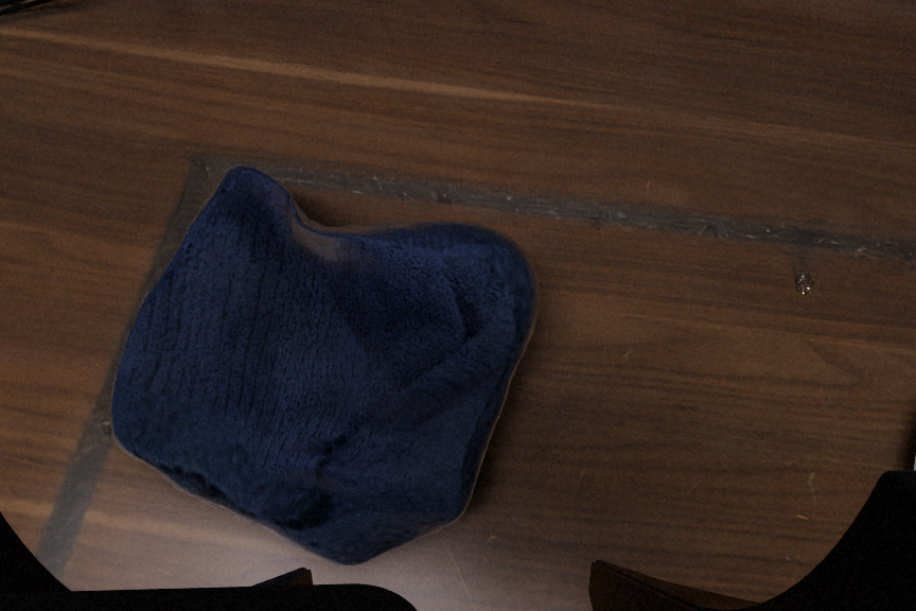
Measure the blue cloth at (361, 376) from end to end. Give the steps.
Physical size ≈ 21.8 cm
Edges: (145, 295), (494, 427)
Apparent size = sqrt((494 - 145)^2 + (427 - 295)^2) = 373 px
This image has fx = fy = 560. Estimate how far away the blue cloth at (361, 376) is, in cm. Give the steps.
Distance = focal length * physical size / apparent size = 560 * 21.8 / 373 = 32.7 cm
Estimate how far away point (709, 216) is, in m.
0.412
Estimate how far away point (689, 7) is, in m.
0.492
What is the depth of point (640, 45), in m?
0.474
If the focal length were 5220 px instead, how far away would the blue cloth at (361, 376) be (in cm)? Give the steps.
Distance = focal length * physical size / apparent size = 5220 * 21.8 / 373 = 305.1 cm
